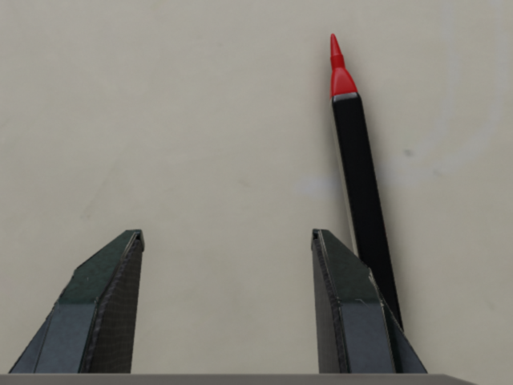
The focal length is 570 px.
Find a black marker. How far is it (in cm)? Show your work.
Position in the image: (356, 160)
Opposite edges: (343, 188), (376, 182)
Apparent size = √((376 − 343)² + (188 − 182)²) = 34 px
Real size ≈ 1.1 cm
Distance = focal length × real size ÷ apparent size = 570 × 1.1 ÷ 34 = 18.4 cm
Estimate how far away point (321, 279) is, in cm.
10.9
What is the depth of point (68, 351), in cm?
8.9
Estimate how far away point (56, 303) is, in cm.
9.5
